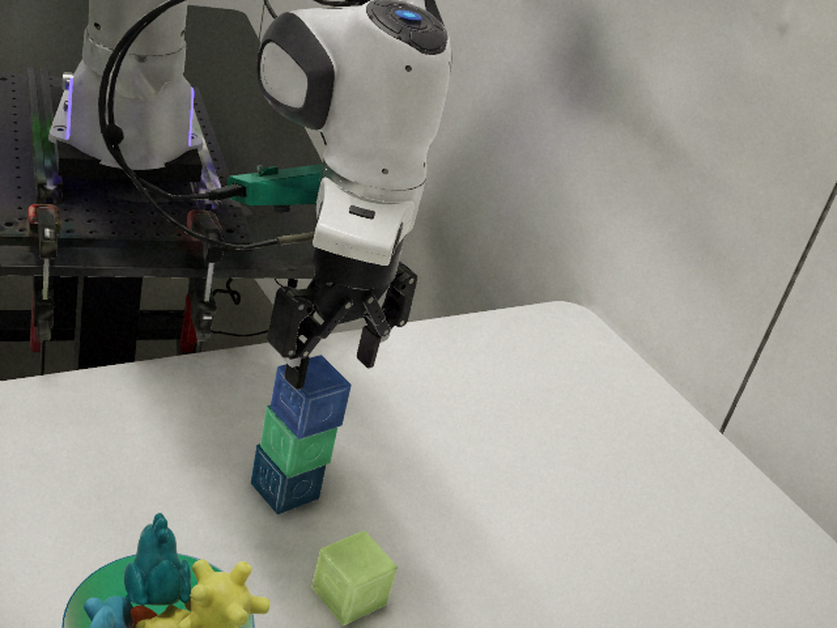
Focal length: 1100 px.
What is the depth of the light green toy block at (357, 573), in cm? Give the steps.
Real size ≈ 7.5 cm
Edges: (323, 601), (384, 551)
Size in pixels = sqrt((384 - 323)^2 + (601 - 551)^2) = 79 px
Distance = focal length * real size / size in pixels = 1100 * 7.5 / 79 = 104.4 cm
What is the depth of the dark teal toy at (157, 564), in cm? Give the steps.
Real size ≈ 7.6 cm
Edges: (157, 512), (157, 605)
Size in pixels = 605 - 512 = 93 px
Distance = focal length * real size / size in pixels = 1100 * 7.6 / 93 = 89.9 cm
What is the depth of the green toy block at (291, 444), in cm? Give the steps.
Real size ≈ 7.4 cm
Edges: (261, 435), (330, 457)
Size in pixels = sqrt((330 - 261)^2 + (457 - 435)^2) = 72 px
Distance = focal length * real size / size in pixels = 1100 * 7.4 / 72 = 113.1 cm
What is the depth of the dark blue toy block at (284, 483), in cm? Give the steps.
Real size ≈ 7.4 cm
Edges: (252, 473), (320, 495)
Size in pixels = sqrt((320 - 252)^2 + (495 - 473)^2) = 71 px
Distance = focal length * real size / size in pixels = 1100 * 7.4 / 71 = 114.6 cm
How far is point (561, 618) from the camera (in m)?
1.099
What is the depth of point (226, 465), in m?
1.177
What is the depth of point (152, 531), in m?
0.919
